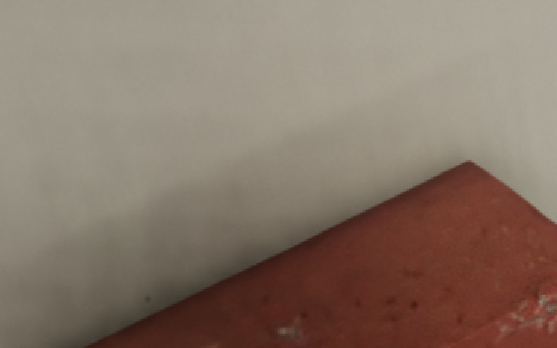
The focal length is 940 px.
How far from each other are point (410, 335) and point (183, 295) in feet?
0.176

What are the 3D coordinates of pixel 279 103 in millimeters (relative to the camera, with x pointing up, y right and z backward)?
(14, 0, -189)

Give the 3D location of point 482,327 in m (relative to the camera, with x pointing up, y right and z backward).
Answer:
(-0.027, 0.035, -0.162)

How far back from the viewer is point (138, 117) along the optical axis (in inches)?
7.05

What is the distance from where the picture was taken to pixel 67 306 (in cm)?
18.9

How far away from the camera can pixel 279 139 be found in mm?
192

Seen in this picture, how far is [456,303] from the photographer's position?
17.0cm

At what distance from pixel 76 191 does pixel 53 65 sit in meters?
0.025

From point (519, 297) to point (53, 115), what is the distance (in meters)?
0.090

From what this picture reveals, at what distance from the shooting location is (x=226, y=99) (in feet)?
0.604

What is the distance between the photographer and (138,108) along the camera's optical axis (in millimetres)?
178

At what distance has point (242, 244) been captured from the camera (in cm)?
19.8

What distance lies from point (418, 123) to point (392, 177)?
1.3 centimetres

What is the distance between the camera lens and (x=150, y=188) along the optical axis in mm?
186

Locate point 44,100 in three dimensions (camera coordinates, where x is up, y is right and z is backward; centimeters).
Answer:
(1.3, -4.2, -17.2)

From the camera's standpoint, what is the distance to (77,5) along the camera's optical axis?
0.167 m

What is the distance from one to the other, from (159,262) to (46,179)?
0.098 ft

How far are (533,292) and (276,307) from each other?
5.0cm
